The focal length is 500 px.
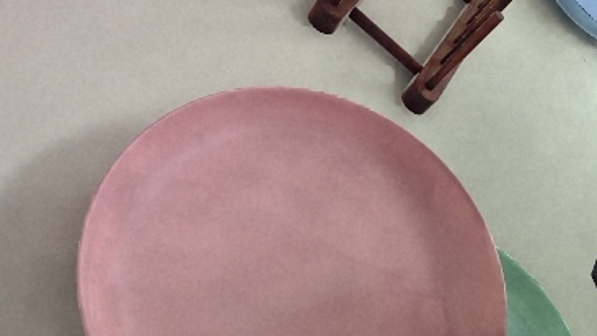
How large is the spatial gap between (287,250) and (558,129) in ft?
1.186

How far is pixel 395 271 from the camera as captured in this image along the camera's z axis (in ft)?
0.820

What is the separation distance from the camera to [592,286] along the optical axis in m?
0.383

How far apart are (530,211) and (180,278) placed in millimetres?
302

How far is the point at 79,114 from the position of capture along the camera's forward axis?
27.9 cm

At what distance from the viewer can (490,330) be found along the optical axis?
225mm

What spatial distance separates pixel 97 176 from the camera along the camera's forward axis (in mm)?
266

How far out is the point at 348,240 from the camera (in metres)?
0.253

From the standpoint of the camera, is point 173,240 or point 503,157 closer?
point 173,240

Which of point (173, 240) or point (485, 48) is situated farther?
point (485, 48)

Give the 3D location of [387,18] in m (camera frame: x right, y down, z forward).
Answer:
(0.079, -0.128, 0.439)

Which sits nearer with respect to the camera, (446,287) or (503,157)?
(446,287)

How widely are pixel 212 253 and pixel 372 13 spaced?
283mm

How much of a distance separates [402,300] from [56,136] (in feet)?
0.631

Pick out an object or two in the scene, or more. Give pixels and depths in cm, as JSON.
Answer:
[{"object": "wooden dish rack", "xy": [424, 90], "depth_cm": 38.3}]

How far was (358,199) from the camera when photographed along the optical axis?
26.9 centimetres

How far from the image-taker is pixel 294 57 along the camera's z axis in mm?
367

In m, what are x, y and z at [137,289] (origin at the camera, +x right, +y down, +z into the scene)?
(-0.066, 0.051, 0.211)
